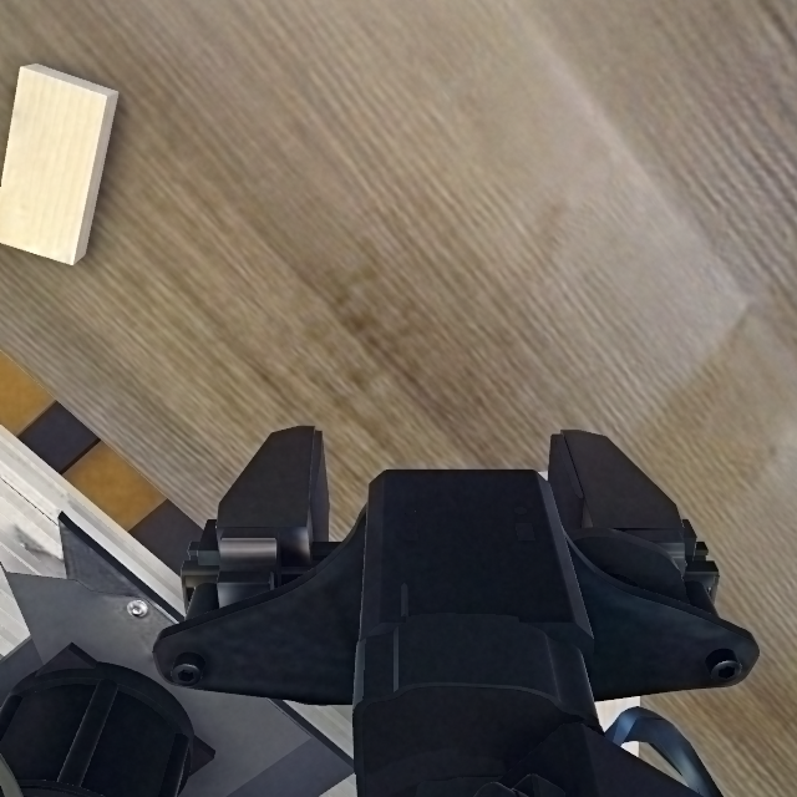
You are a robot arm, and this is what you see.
<question>In your own frame, how far and which ways do you need to move to touch the flat wooden block at (64, 176)?
A) right 124mm, then up 40mm, then forward 129mm
B) right 124mm, then down 40mm, then forward 129mm
C) left 124mm, then up 40mm, then forward 129mm
D) left 124mm, then down 40mm, then forward 129mm</question>
<answer>C</answer>
<question>side-to-side offset of point (238, 370) from fingertips
A) left 73mm
B) right 73mm</question>
<answer>A</answer>
<question>How far ahead of the fingertips is point (776, 219), measured along the gripper's pointing direction?
A) 214mm
B) 100mm
C) 313mm
D) 146mm</question>
<answer>D</answer>
<question>distance left right from fingers to point (443, 28)?</question>
<answer>Right 6mm</answer>
<question>how to center the jaws on point (776, 219)? left or right, up or down, how much
A) left 131mm, then up 20mm
B) right 131mm, then up 20mm
C) right 131mm, then down 20mm
D) left 131mm, then down 20mm</question>
<answer>B</answer>
<question>How far should the end effector advance along its axis to be level with point (238, 370)?
A) 51mm
B) 142mm
C) 85mm
D) 236mm</question>
<answer>B</answer>
